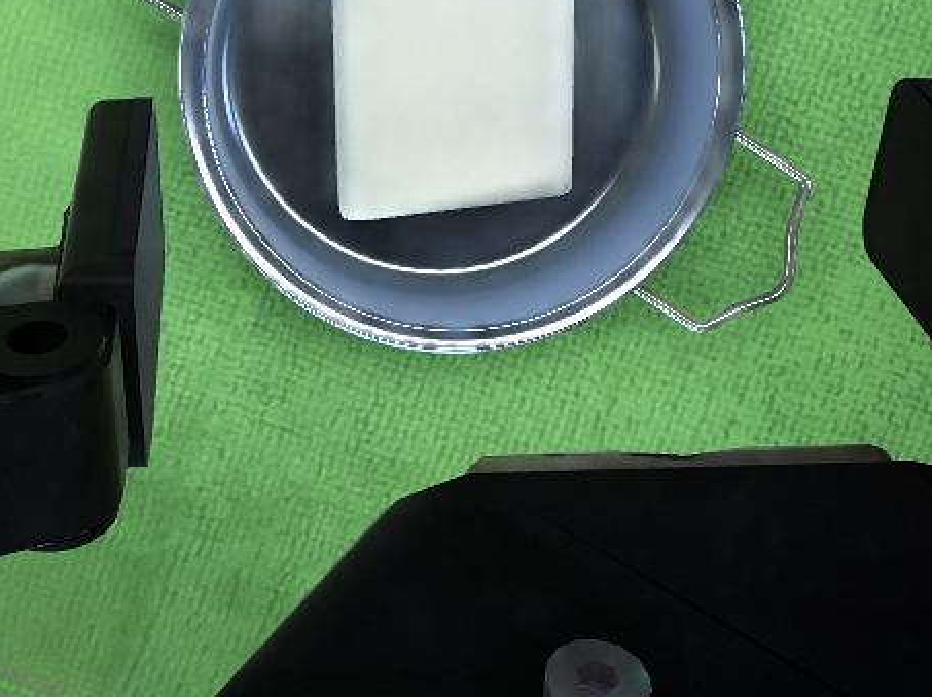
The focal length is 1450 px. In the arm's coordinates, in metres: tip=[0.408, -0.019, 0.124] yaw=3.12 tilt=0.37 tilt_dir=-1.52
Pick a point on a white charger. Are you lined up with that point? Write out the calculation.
White charger: pixel (480, 46)
Where the gripper would land: (429, 88)
Offset right in the image ≈ 0.009 m
Offset up in the image ≈ 0.008 m
Image right, in the arm's axes = (cos(yaw), sin(yaw)) = (cos(3.12), sin(3.12)) = (-1.000, 0.022)
Image up, in the arm's axes = (-sin(yaw), cos(yaw)) = (-0.022, -1.000)
Move = offset right × image right + offset up × image up = 0.009 × (-1.000, 0.022) + 0.008 × (-0.022, -1.000) = (-0.009, -0.008) m
Target = tip + move = (0.408, -0.019) + (-0.009, -0.008) = (0.399, -0.027) m
Length of the move = √((-0.009)² + (-0.008)²) = 0.012 m
Lined up (within 0.02 m)? 0.012 < 0.02, so yes
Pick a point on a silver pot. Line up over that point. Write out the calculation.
Silver pot: pixel (568, 249)
Where the gripper would land: (429, 88)
Offset right in the image ≈ 0.029 m
Offset up in the image ≈ -0.033 m
Image right, in the arm's axes = (cos(yaw), sin(yaw)) = (cos(3.12), sin(3.12)) = (-1.000, 0.022)
Image up, in the arm's axes = (-sin(yaw), cos(yaw)) = (-0.022, -1.000)
Move = offset right × image right + offset up × image up = 0.029 × (-1.000, 0.022) + (-0.033) × (-0.022, -1.000) = (-0.028, 0.034) m
Target = tip + move = (0.408, -0.019) + (-0.028, 0.034) = (0.380, 0.015) m
Length of the move = √((-0.028)² + 0.034²) = 0.044 m
Lined up before the move (within 0.02 m)? 0.044 ≥ 0.02, so no
